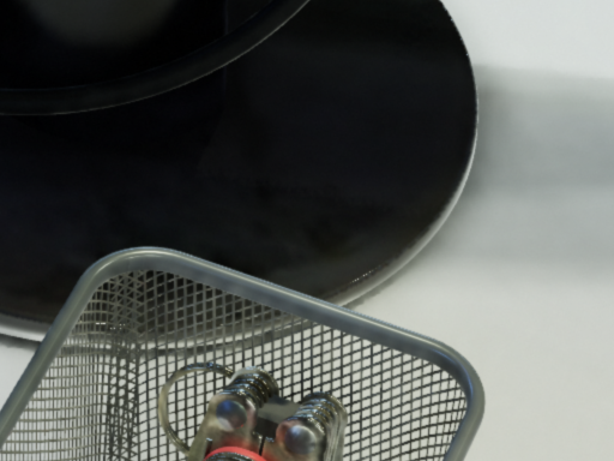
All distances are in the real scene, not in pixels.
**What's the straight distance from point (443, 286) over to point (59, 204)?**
106 mm

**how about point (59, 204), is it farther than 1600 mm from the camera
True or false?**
false

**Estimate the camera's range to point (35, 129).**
1099 mm

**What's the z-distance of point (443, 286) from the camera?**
1095 mm

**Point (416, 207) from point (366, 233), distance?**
19 mm

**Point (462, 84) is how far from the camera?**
1139 mm

